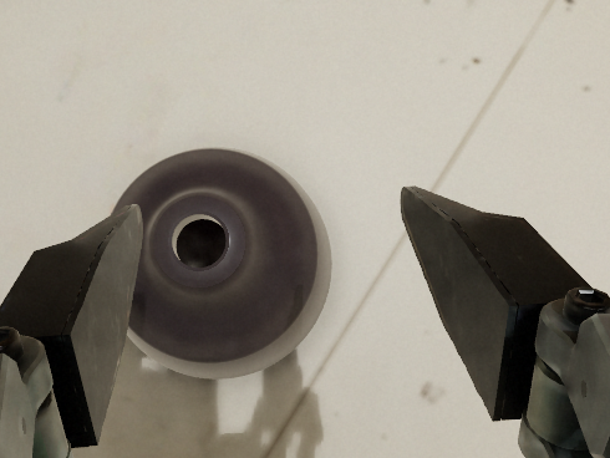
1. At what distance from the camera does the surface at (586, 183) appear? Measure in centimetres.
31.3
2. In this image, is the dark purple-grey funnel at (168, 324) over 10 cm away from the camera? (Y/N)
Y.
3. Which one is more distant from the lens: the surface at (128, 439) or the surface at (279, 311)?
surface at (128, 439)
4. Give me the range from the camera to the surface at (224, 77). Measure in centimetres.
31.0
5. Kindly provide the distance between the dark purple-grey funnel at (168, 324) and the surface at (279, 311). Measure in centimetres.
4.4
